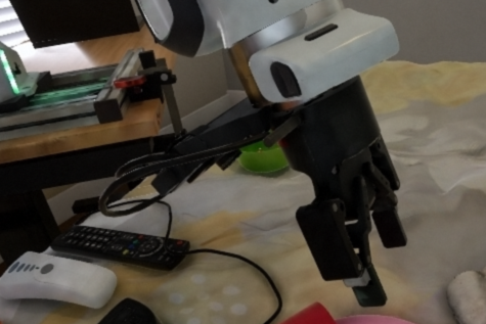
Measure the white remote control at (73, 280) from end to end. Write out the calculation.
True size ≈ 13.8 cm
Opposite edges: (4, 273), (116, 285)
Apparent size = √((116 - 4)² + (285 - 273)²) = 113 px
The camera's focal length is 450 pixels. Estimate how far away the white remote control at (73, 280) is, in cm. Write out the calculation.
Distance from the camera = focal length · true size / apparent size = 450 · 13.8 / 113 = 55.0 cm
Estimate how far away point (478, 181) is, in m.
0.599
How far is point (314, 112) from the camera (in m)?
0.303
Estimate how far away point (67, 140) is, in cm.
75.3
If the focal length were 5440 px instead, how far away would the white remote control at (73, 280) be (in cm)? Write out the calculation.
Distance from the camera = focal length · true size / apparent size = 5440 · 13.8 / 113 = 664.4 cm
